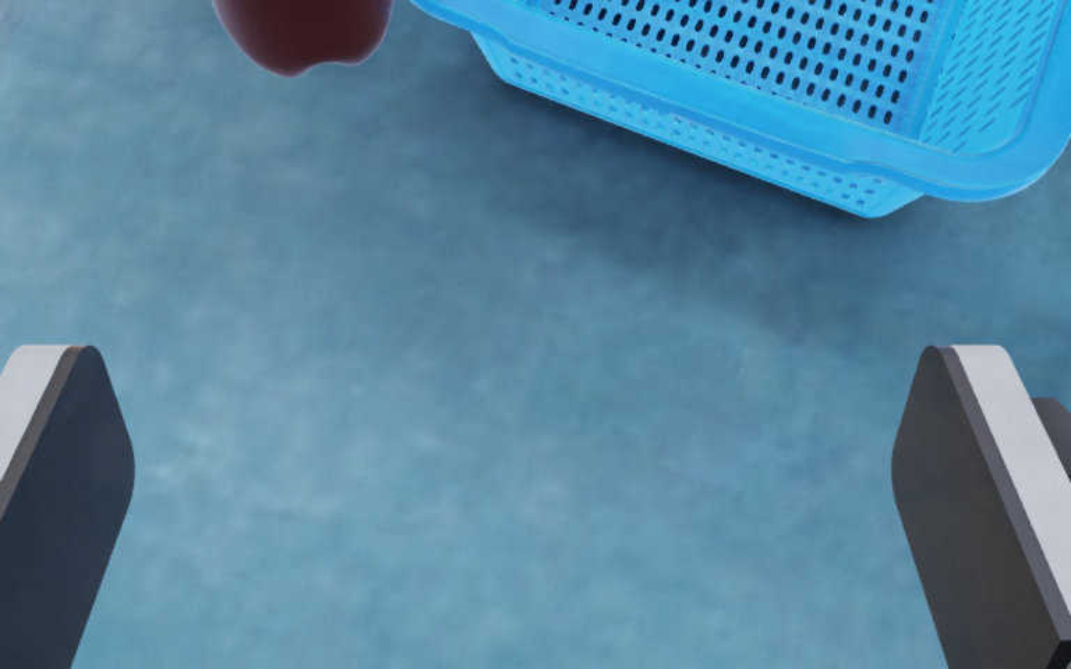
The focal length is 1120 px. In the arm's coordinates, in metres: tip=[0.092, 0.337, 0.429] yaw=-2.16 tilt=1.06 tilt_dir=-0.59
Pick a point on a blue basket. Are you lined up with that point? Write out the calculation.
Blue basket: pixel (999, 92)
Where the gripper would land if lowered straight down: (527, 636)
Offset right in the picture ~ 0.187 m
Offset up in the picture ~ 0.203 m
Picture right, in the arm's axes = (cos(yaw), sin(yaw)) = (cos(-2.16), sin(-2.16)) = (-0.556, -0.831)
Picture up, in the arm's axes = (-sin(yaw), cos(yaw)) = (0.831, -0.556)
Move = offset right * picture right + offset up * picture up = 0.187 * (-0.556, -0.831) + 0.203 * (0.831, -0.556) = (0.065, -0.268) m
Target = tip + move = (0.092, 0.337) + (0.065, -0.268) = (0.157, 0.069) m
Distance to move = sqrt(0.065**2 + (-0.268)**2) = 0.276 m
Lined up (within 0.02 m)? 0.276 >= 0.02, so no
